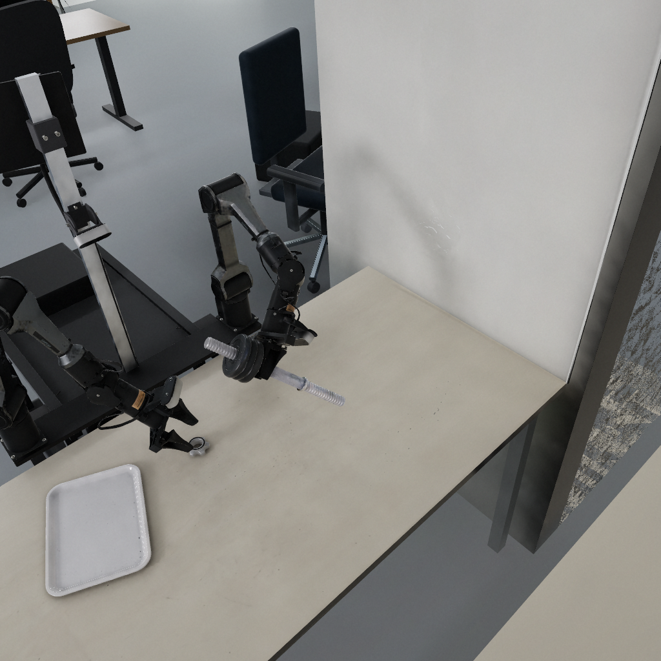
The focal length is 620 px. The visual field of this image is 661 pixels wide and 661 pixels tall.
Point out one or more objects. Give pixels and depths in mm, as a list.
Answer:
- office chair [263,128]: 2989 mm
- white tray [84,511]: 1300 mm
- silver dumbbell bar [301,384]: 1339 mm
- black plate [233,366]: 1249 mm

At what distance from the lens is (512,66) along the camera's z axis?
48.31 inches

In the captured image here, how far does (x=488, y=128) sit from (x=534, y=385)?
617 mm

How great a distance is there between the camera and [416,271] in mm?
1763

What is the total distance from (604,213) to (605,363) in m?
0.436

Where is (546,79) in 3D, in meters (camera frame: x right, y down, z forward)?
(0.412, -0.479, 1.186)

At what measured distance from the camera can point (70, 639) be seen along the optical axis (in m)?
1.106

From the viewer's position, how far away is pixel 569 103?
3.847 feet

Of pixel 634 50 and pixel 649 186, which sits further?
pixel 649 186

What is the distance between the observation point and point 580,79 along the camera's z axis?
3.722 feet

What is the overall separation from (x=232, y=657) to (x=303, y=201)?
227.9 cm

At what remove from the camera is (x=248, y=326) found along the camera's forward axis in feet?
5.533

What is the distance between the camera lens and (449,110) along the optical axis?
4.596 ft

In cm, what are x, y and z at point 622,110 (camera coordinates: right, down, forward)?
(51.8, -39.1, 110.2)

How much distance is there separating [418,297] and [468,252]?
10.64 inches

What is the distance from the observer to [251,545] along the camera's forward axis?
122.8cm

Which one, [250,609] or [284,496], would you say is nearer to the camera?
[250,609]

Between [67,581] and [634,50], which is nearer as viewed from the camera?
[634,50]
